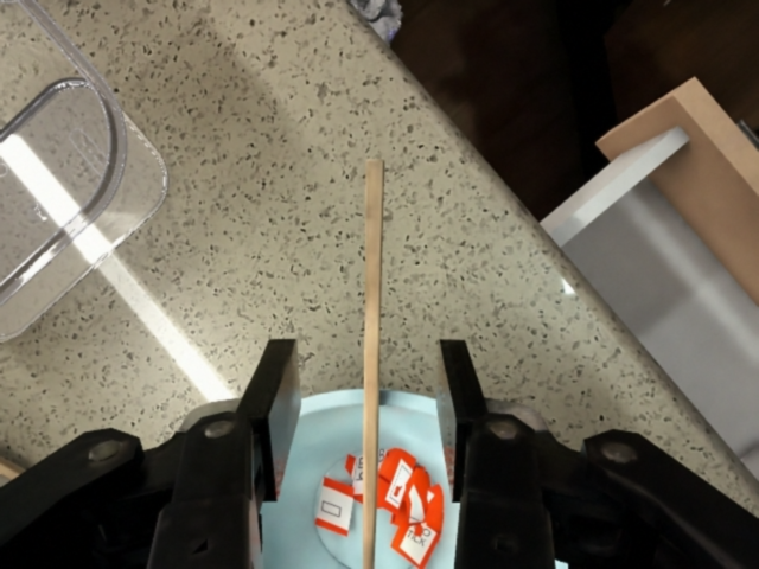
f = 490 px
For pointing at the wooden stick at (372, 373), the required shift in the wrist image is down.
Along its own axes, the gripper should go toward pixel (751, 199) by 248 mm to the right and 12 mm up.
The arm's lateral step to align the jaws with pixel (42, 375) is 201 mm to the left.
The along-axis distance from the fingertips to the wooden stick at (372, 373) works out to 51 mm.
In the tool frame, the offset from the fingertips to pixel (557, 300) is 107 mm to the right, 37 mm down and 145 mm forward.
